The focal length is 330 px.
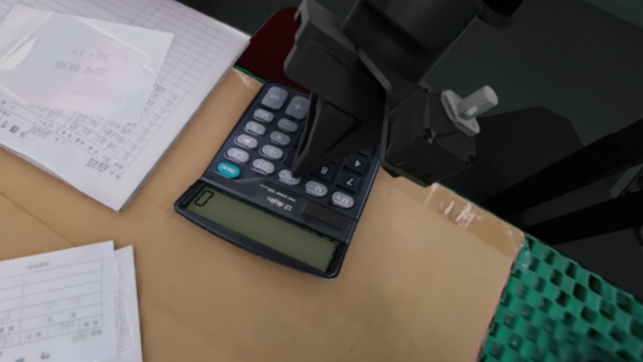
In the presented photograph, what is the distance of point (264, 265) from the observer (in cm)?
24.5

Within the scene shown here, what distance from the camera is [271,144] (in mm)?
260

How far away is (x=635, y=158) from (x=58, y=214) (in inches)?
28.59

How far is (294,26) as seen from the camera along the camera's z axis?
0.725m

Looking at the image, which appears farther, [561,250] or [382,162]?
[561,250]

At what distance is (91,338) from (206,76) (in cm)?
21.8

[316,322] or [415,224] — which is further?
[415,224]

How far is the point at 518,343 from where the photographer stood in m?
0.247

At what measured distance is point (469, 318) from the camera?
0.244 metres

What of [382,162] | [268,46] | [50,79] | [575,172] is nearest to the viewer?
[382,162]

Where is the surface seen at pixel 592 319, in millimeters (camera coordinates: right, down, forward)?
(211, 108, 258)

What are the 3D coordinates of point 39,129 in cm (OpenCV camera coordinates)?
(-22.7, -4.2, 26.1)

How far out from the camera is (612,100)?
1.309 meters

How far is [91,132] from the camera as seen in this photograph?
0.862ft

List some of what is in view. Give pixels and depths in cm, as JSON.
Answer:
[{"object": "white paper slip", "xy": [93, 65], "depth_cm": 28.5}]

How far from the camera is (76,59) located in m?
0.286

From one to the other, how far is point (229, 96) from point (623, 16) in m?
1.961

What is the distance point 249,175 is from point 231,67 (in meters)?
0.122
